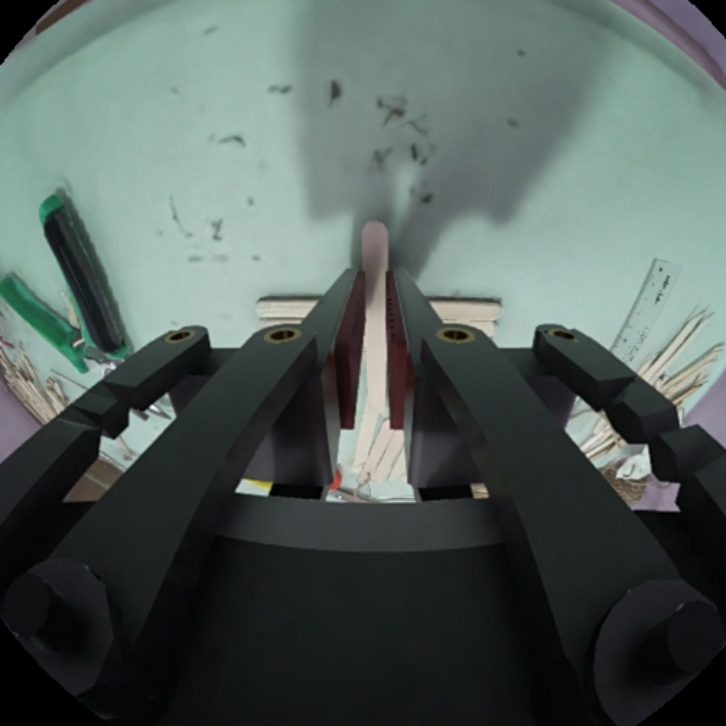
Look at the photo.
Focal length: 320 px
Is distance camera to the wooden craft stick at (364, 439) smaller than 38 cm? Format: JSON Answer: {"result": true}
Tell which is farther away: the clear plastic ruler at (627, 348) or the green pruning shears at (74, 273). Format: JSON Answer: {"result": "clear plastic ruler"}
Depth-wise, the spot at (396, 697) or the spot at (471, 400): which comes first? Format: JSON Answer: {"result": "spot at (396, 697)"}
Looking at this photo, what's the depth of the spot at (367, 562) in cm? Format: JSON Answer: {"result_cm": 2.1}
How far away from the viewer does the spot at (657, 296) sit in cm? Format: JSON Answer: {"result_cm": 12.2}
